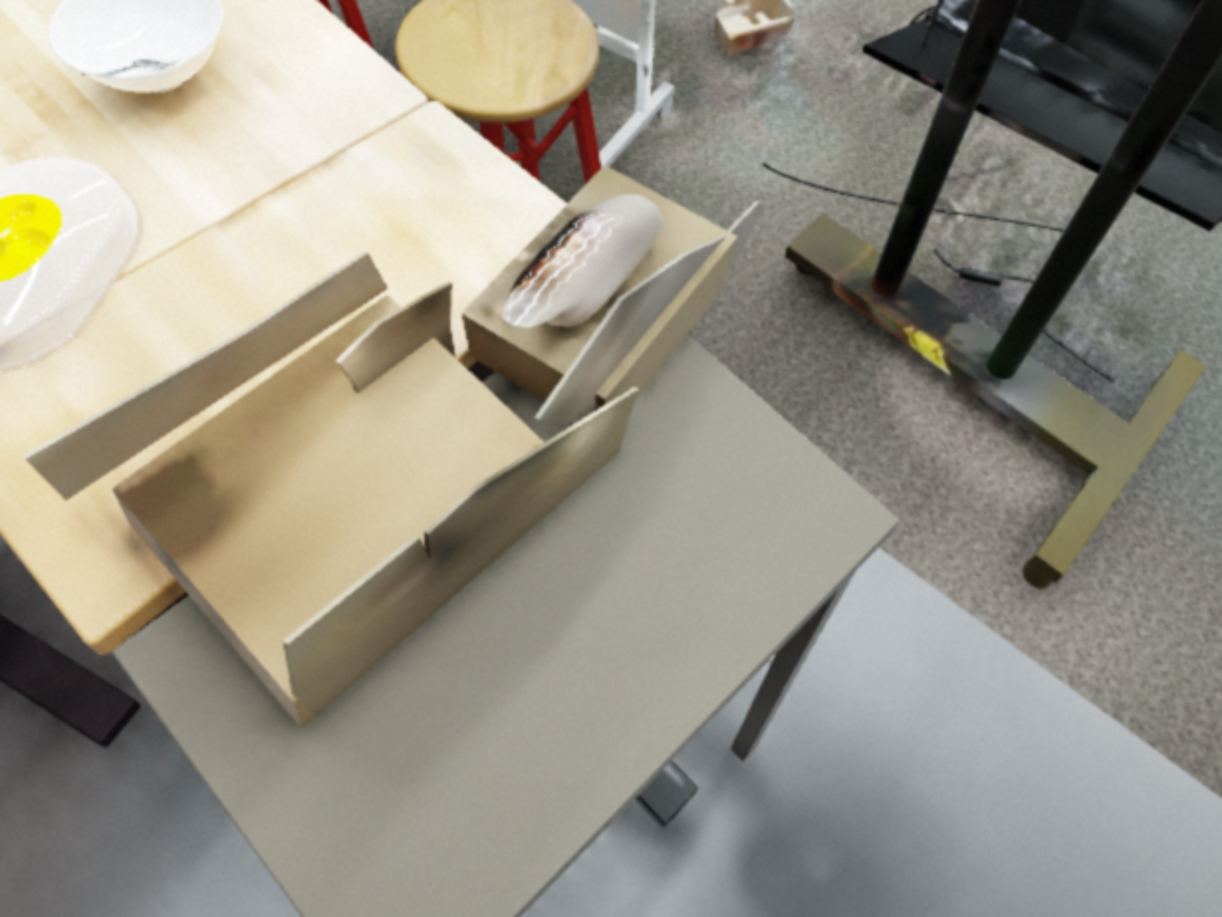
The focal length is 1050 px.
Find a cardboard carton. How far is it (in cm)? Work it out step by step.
Pixel: (387, 409)
Opposite edges: (296, 357), (481, 573)
Apparent size = sqrt((481 - 296)^2 + (573 - 357)^2) = 284 px
True size: about 25.1 cm
Depth = focal length * true size / apparent size = 1050 * 25.1 / 284 = 92.8 cm
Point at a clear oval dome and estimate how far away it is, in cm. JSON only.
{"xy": [10, 266], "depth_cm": 96.2}
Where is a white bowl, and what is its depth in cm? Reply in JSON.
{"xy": [171, 0], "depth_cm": 117.7}
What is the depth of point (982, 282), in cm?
230.8
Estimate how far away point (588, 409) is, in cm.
92.2
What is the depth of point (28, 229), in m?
0.985
